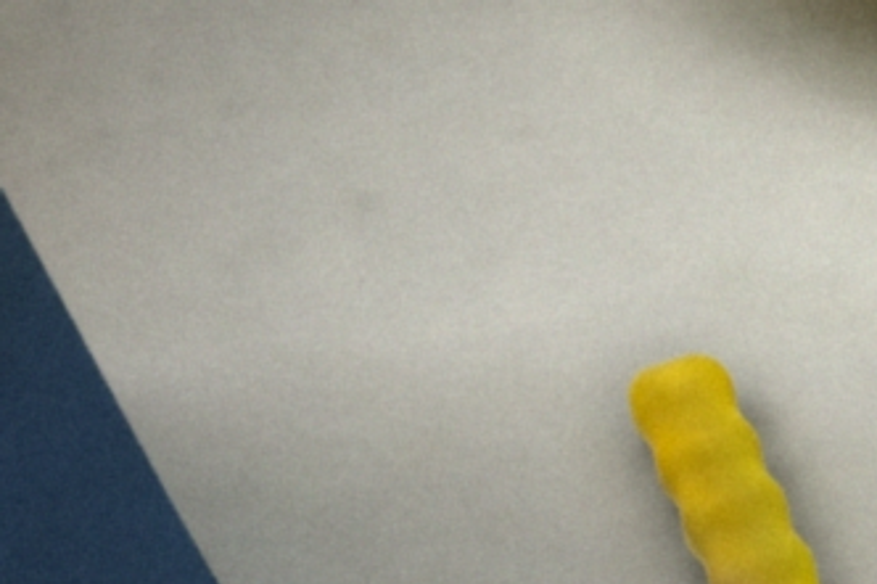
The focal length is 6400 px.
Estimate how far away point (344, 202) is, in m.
0.832
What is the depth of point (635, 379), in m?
0.799
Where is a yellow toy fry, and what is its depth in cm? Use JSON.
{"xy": [725, 537], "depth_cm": 78.0}
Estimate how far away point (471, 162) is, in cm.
83.5
